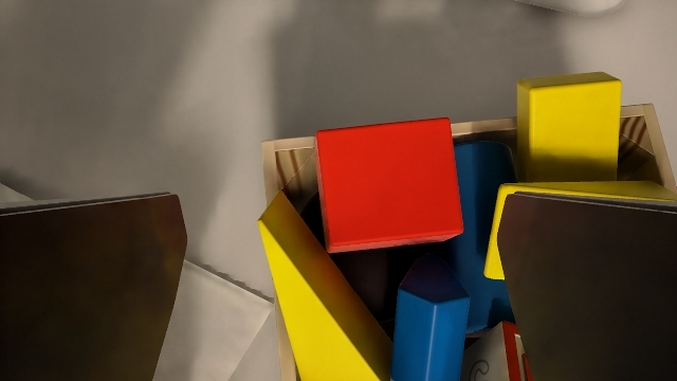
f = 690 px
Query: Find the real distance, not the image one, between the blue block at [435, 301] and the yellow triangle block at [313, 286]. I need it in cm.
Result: 3.5
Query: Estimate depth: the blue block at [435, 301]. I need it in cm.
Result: 19.6
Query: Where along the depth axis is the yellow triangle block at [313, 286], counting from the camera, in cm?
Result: 20.0
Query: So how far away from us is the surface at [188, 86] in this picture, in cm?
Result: 30.4
